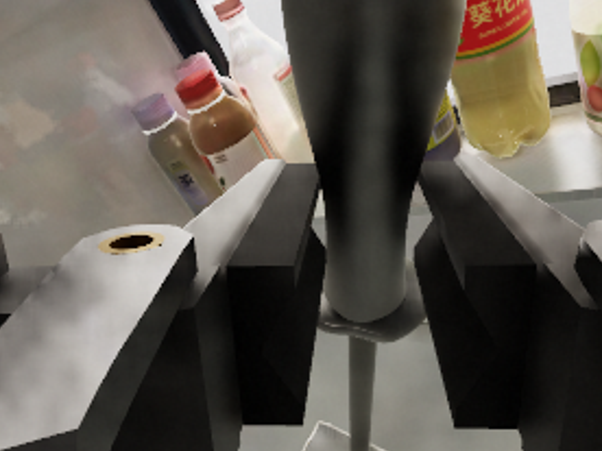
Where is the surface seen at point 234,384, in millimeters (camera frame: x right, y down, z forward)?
(-8, 19, 63)

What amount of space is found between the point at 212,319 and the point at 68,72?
0.545 metres

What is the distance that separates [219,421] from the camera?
56mm

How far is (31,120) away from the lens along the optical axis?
50.0 centimetres

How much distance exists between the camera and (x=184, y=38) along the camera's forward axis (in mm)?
637

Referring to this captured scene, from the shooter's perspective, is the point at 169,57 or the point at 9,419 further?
the point at 169,57

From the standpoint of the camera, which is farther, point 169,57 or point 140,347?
point 169,57

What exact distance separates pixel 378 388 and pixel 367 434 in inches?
13.89

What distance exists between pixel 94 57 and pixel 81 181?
0.418 ft

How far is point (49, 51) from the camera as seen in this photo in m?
0.520

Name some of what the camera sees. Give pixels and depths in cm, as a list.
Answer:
- brown bottle [219, 127]: 52.9 cm

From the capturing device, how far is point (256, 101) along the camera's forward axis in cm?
57.2

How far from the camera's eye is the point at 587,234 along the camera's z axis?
0.157ft

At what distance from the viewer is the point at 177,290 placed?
0.047m

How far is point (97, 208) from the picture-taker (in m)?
0.545

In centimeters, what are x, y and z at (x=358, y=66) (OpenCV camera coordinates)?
(0.8, -2.1, 7.2)

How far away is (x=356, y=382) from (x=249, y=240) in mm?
112
